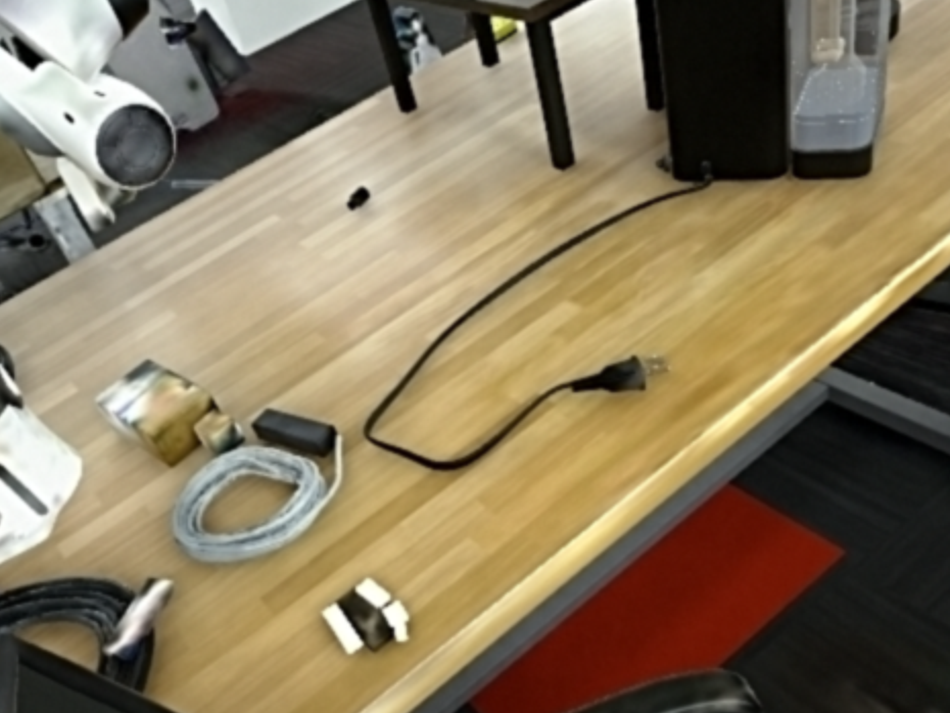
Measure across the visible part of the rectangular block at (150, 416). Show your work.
Actual span ≈ 7.9 cm
Opposite edges: (133, 443), (178, 375)
Span in the image = sqrt((178 - 133)^2 + (443 - 375)^2) = 82 px
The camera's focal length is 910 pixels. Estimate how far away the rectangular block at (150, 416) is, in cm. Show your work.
Distance = focal length * actual span / span in the image = 910 * 7.9 / 82 = 87.7 cm
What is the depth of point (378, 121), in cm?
136.1
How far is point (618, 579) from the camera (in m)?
1.548
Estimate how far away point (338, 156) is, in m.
1.309
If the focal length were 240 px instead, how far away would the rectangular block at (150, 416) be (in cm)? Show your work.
Distance = focal length * actual span / span in the image = 240 * 7.9 / 82 = 23.1 cm
